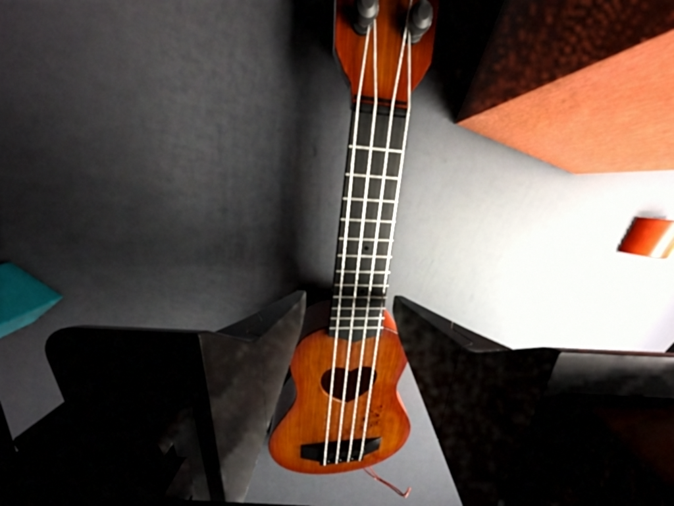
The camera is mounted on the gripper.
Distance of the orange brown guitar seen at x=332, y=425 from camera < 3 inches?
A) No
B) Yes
A
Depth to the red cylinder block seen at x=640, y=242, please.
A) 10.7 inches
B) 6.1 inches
B
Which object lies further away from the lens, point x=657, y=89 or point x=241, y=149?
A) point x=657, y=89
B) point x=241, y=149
B
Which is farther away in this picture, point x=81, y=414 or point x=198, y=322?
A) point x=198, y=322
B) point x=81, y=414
A
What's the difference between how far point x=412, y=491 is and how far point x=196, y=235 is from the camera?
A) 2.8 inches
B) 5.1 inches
B
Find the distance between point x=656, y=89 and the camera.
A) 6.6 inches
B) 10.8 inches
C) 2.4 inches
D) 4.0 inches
C
